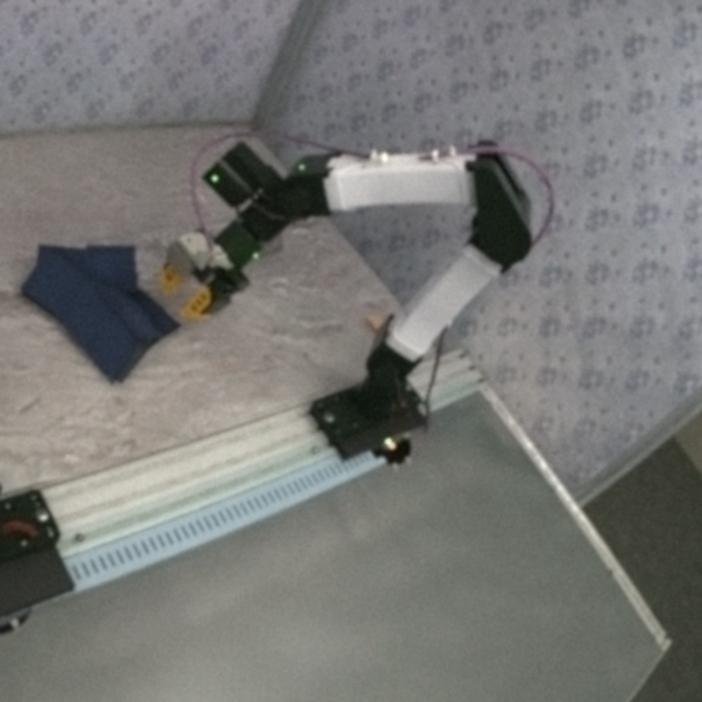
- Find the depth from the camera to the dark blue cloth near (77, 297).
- Around 857 millimetres.
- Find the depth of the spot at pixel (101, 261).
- Around 902 millimetres.
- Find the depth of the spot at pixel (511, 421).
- Around 1201 millimetres.
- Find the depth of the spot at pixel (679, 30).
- Around 821 millimetres.
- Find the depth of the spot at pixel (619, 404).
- Around 1045 millimetres.
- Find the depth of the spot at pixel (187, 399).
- Around 893 millimetres.
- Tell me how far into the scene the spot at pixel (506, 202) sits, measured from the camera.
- Around 716 millimetres.
